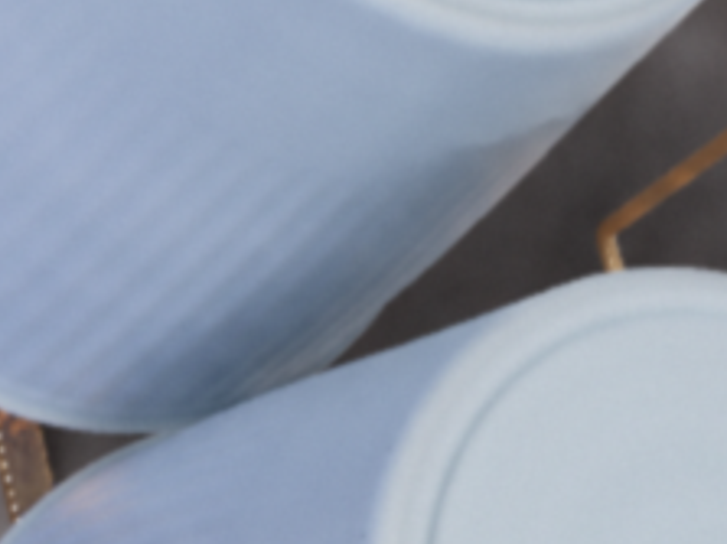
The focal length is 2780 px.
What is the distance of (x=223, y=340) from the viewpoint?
0.29 meters

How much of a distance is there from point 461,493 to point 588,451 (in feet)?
0.04

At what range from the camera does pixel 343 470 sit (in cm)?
22.1

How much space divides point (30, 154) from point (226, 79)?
0.107 feet

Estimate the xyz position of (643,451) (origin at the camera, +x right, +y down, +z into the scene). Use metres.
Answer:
(0.022, 0.014, 0.220)

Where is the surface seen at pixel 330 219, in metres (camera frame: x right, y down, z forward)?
(-0.003, -0.005, 0.259)

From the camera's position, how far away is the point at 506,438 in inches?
8.51

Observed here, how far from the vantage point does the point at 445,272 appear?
38.0 centimetres

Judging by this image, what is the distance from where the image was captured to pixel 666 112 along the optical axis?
1.304 ft

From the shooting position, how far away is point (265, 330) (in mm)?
289

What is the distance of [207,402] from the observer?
31.5cm

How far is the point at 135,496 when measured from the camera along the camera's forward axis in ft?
0.89

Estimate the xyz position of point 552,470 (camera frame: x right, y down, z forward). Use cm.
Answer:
(1.5, 1.5, 21.7)

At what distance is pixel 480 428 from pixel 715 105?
19.3 centimetres

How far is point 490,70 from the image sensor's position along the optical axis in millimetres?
230
